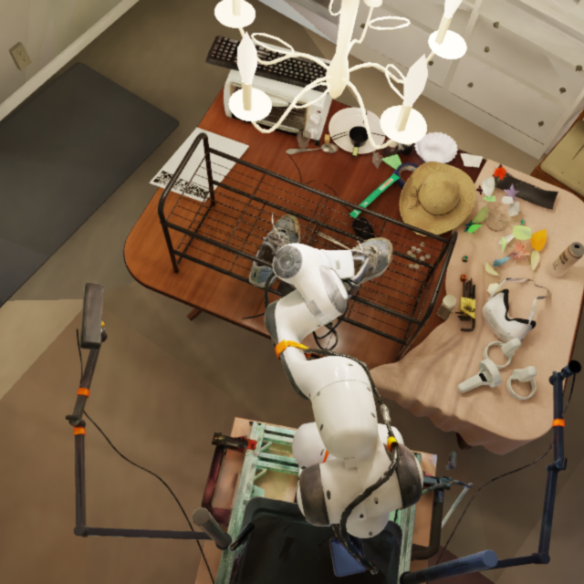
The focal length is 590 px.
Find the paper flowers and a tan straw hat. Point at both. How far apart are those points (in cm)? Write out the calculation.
Paper flowers: pixel (523, 234), depth ~ 207.6 cm
Tan straw hat: pixel (433, 209), depth ~ 208.7 cm
Difference in the image plane ~ 32.5 cm
Depth difference = 208.7 - 207.6 = 1.1 cm
Total distance = sqrt(difference in the image plane**2 + depth difference**2) = sqrt(32.5**2 + 1.1**2) = 32.5 cm
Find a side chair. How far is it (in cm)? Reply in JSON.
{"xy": [572, 161], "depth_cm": 279.1}
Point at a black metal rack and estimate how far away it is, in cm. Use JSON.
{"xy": [161, 201], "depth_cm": 159.2}
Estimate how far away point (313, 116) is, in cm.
210.6
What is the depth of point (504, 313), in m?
1.958
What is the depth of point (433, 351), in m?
1.947
